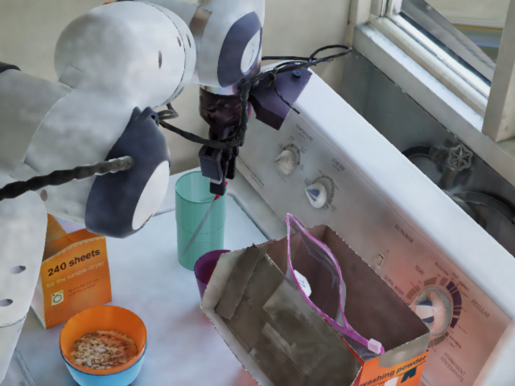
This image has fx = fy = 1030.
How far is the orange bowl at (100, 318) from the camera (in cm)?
138.5
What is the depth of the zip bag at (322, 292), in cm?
127.5
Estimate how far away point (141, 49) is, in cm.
92.9
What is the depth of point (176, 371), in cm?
143.8
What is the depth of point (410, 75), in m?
1.751
